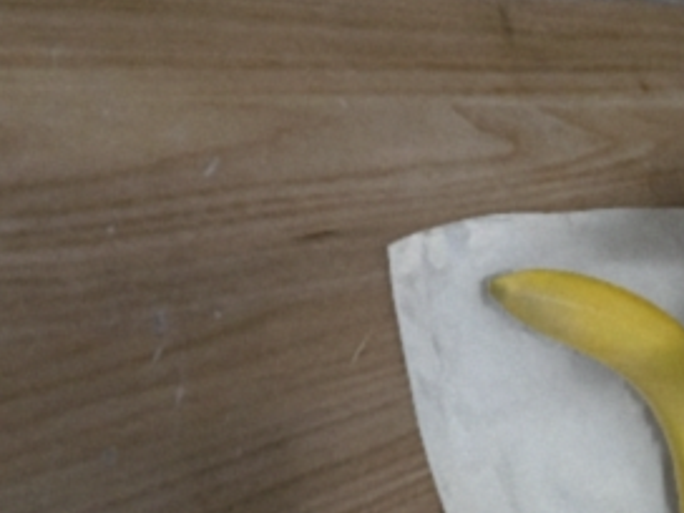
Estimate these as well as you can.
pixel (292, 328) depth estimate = 22.6 cm.
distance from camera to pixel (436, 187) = 27.1 cm.
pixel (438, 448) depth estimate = 23.5 cm.
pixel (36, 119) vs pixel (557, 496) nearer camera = Pixel (36, 119).
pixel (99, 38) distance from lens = 22.8 cm.
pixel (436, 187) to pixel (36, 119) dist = 15.6 cm.
